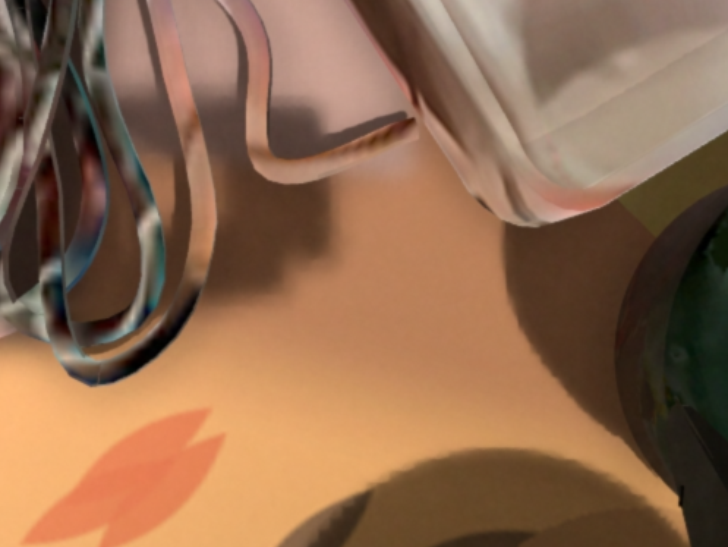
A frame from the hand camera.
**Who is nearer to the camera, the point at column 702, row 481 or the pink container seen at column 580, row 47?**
the point at column 702, row 481

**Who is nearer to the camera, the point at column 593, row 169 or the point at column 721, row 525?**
the point at column 721, row 525

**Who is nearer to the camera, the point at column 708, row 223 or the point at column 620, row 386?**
the point at column 708, row 223

